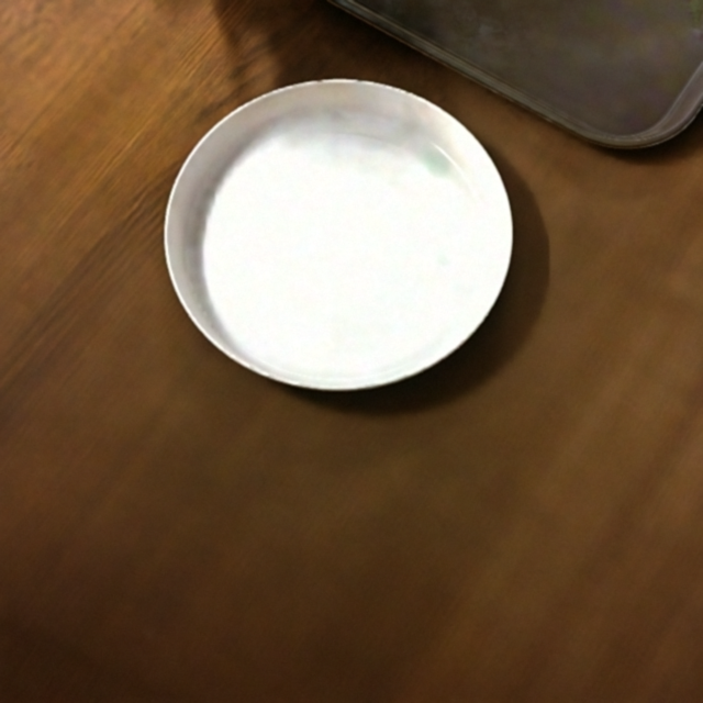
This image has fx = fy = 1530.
Question: how far between the white plate at (417, 222) and the spot at pixel (45, 442)
Answer: 231 mm or so.

Question: Tell me the distance from the viewpoint to the white plate at (417, 222).
Answer: I'd say 836 mm.

Question: Say the depth of the spot at pixel (623, 155).
Answer: Close to 857 mm.

